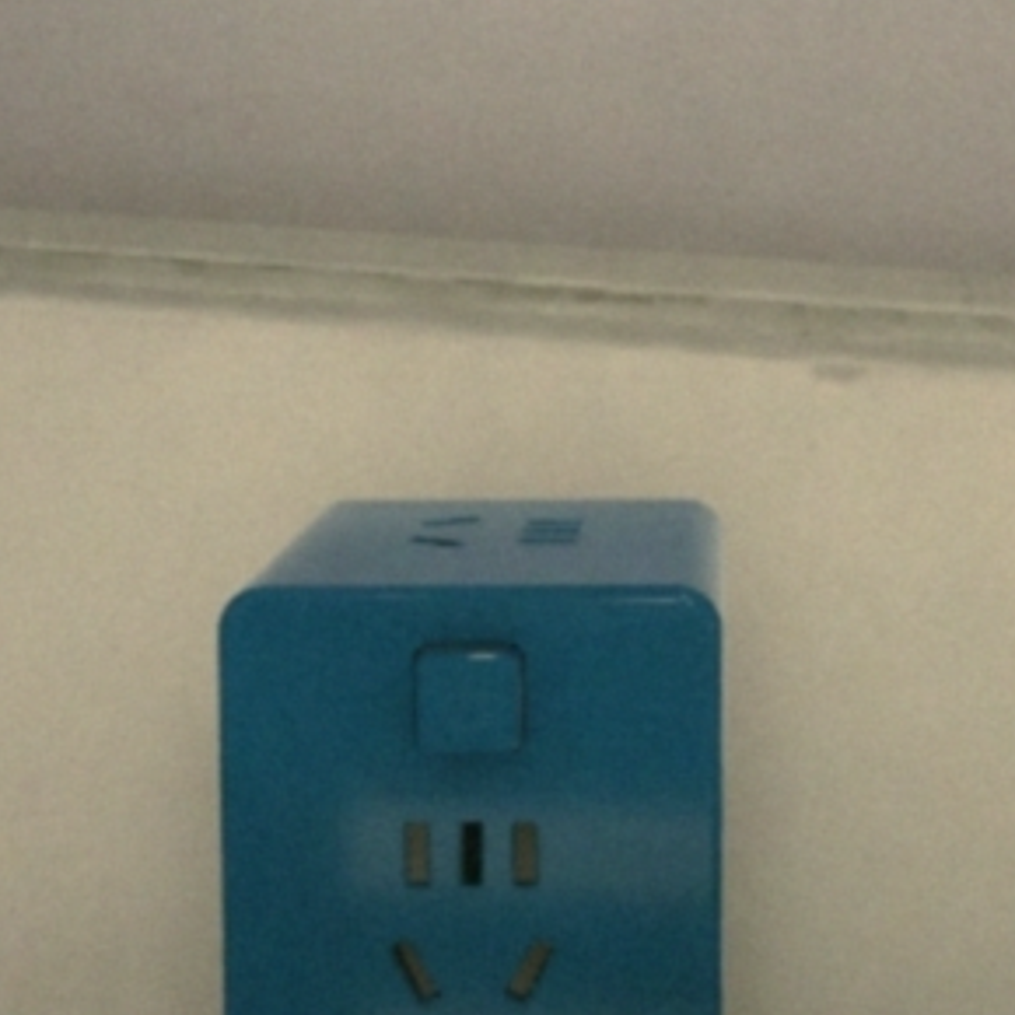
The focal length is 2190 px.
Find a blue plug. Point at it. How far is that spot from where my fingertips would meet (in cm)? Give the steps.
Where the fingertips would meet: pixel (683, 497), depth ≈ 12.2 cm
Blue plug: pixel (491, 876), depth ≈ 25.9 cm
Ahead = object depth - fingertip depth = 25.9 - 12.2 = 13.7 cm
Right of the fingertips ≈ -2.8 cm
Down from the fingertips ≈ 6.1 cm
Straight-line distance = √(ahead² + right² + down²) = √(13.7² + (-2.8)² + 6.1²) = 15.3 cm
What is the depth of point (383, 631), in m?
0.257
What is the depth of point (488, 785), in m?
0.258
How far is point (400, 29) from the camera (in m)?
0.410
